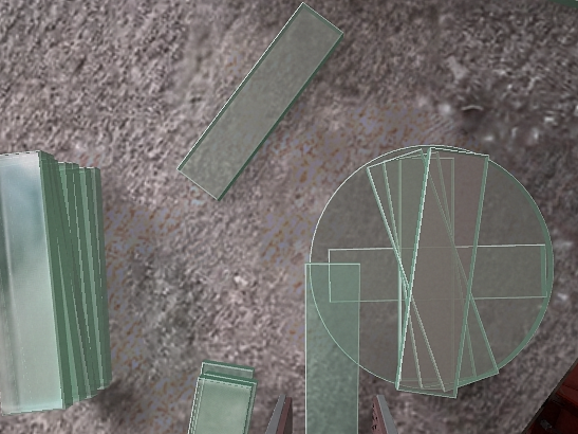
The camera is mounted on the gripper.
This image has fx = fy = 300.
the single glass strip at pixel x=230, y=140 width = 30 millimeters.
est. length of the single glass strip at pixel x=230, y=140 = 121 millimeters.
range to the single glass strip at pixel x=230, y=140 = 173 millimeters.
